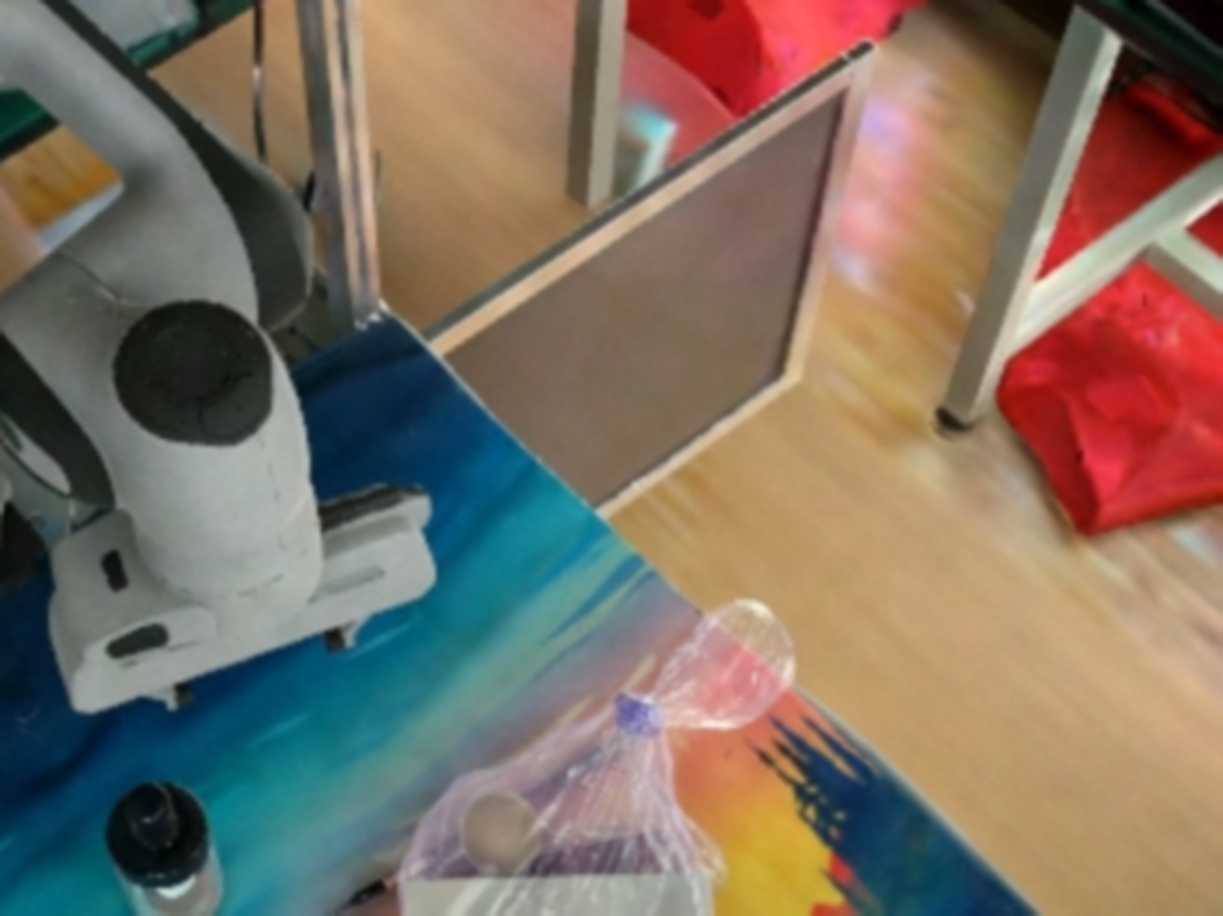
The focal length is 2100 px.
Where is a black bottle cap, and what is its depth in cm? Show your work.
Pixel: (165, 827)
Opposite edges: (105, 835), (211, 835)
Apparent size = 211 − 105 = 106 px
Actual size ≈ 6.7 cm
Distance from the camera = focal length × actual size / apparent size = 2100 × 6.7 / 106 = 132.7 cm
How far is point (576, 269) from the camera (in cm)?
182.3
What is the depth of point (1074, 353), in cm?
245.9
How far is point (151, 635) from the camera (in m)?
1.009
